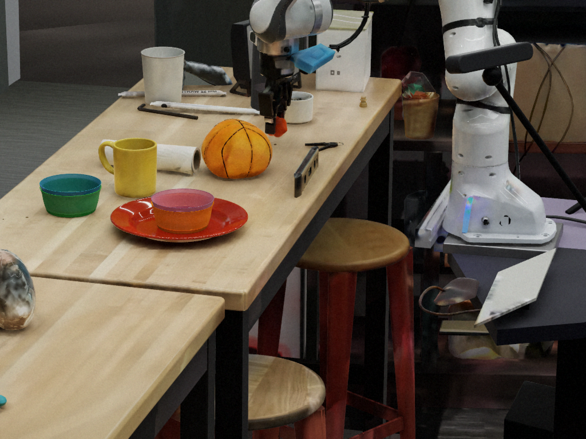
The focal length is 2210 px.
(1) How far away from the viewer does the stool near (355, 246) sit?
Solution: 16.6 feet.
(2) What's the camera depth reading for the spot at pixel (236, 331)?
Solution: 12.8 feet.
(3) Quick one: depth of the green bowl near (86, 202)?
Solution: 13.8 feet.
